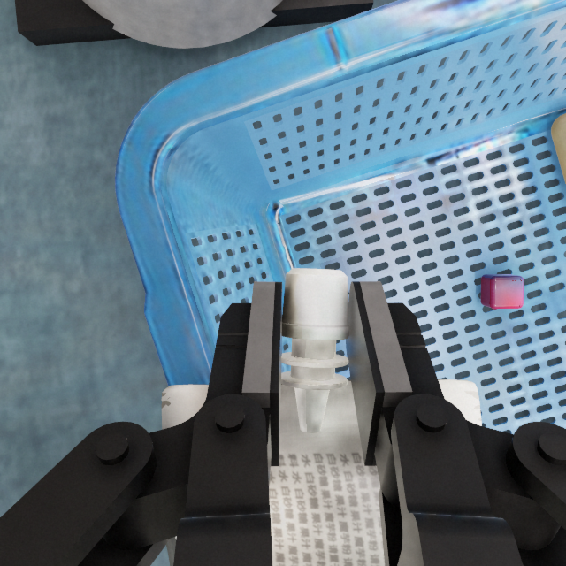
Is the blue plastic basket at (195, 146) more remote from the camera than point (365, 263)?
No
Tell me the distance from the viewpoint to point (526, 27). Use centimeters. Reply in plain English.
The depth is 16.9cm.
Give the depth of point (77, 452) relative to the camera. Use centimeters. Reply in plain English.
About 8.1cm.
At what distance from the camera does point (522, 119) appear? Use centimeters. Reply in plain English.
It's 25.4cm away.
